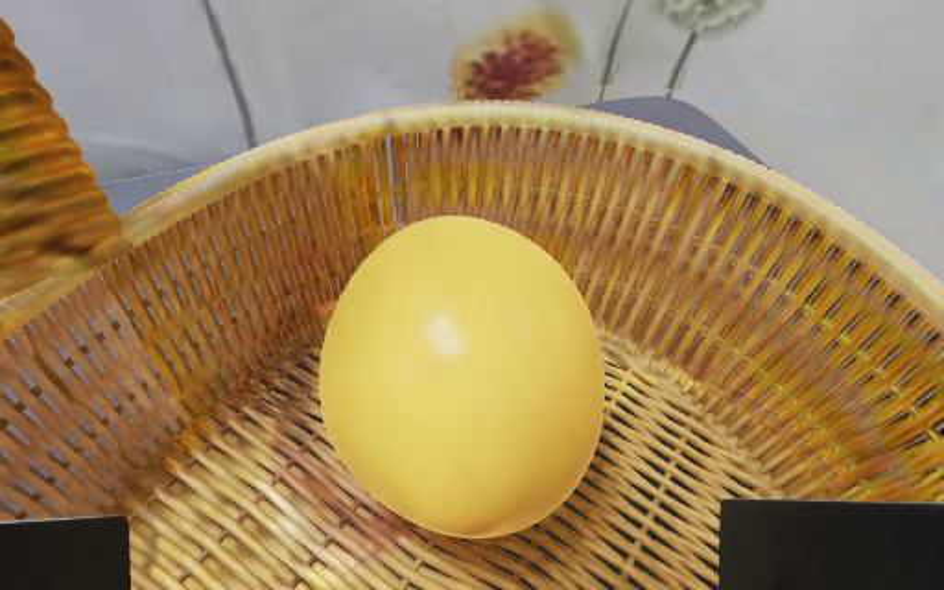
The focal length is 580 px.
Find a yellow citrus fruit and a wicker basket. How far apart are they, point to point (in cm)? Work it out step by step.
Yellow citrus fruit: pixel (406, 360), depth ≈ 12.4 cm
Wicker basket: pixel (69, 238), depth ≈ 12.9 cm
Offset in the image plane ≈ 7.9 cm
Depth offset = 12.9 − 12.4 = 0.5 cm
Distance = √(offset in the image plane² + depth offset²) = √(7.9² + 0.5²) = 7.9 cm
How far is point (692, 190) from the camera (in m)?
0.182
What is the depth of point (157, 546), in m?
0.165
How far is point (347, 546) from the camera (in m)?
0.166
